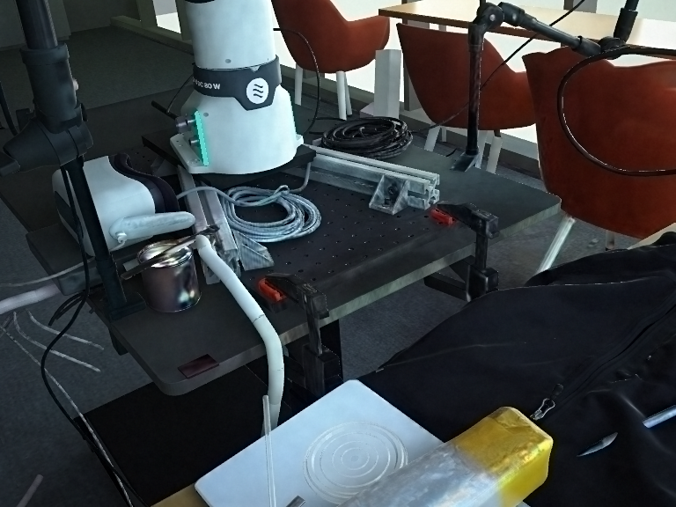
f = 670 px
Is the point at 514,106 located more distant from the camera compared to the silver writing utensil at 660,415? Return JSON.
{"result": true}
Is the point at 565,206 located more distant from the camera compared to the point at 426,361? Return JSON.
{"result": true}
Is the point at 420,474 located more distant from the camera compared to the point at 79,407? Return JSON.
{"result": false}
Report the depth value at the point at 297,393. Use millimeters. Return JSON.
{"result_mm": 1066}
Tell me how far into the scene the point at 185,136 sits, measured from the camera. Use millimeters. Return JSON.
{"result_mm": 1044}
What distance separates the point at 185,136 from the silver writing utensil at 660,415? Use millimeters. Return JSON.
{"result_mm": 756}
